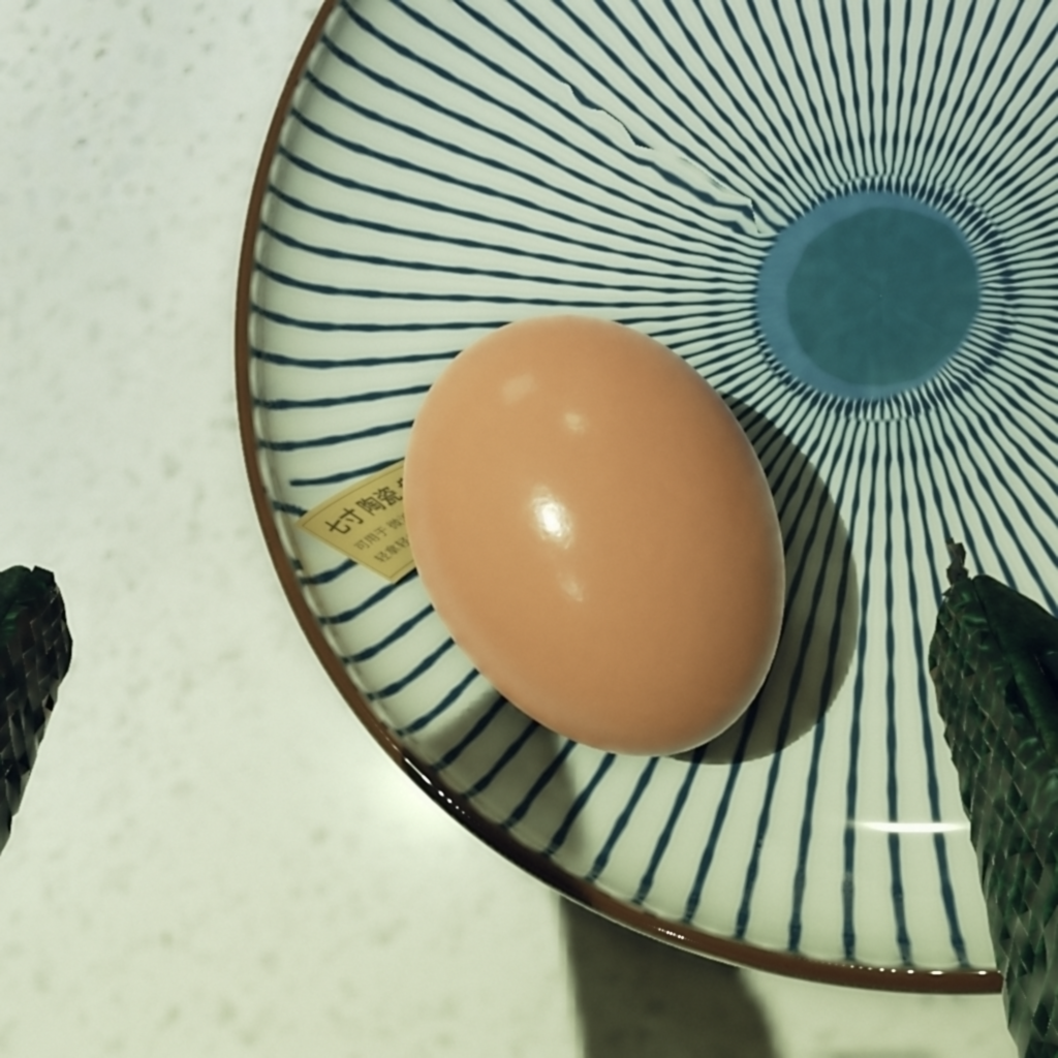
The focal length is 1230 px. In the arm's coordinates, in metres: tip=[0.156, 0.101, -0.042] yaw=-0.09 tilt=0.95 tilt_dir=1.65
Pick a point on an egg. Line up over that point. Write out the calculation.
Egg: pixel (530, 468)
Spot straight below the gripper: (571, 674)
Gap right in the picture: about -0.003 m
Gap up in the picture: about 0.022 m
Picture right, in the arm's axes = (cos(yaw), sin(yaw)) = (cos(-0.09), sin(-0.09)) = (0.996, -0.090)
Picture up, in the arm's axes = (-sin(yaw), cos(yaw)) = (0.090, 0.996)
Move = gap right * picture right + gap up * picture up = -0.003 * (0.996, -0.090) + 0.022 * (0.090, 0.996) = (-0.001, 0.022) m
Target = tip + move = (0.156, 0.101) + (-0.001, 0.022) = (0.155, 0.123) m
Length of the move = sqrt((-0.001)^2 + 0.022^2) = 0.022 m
Lined up to begin with (within 0.02 m)? 0.022 >= 0.02, so no
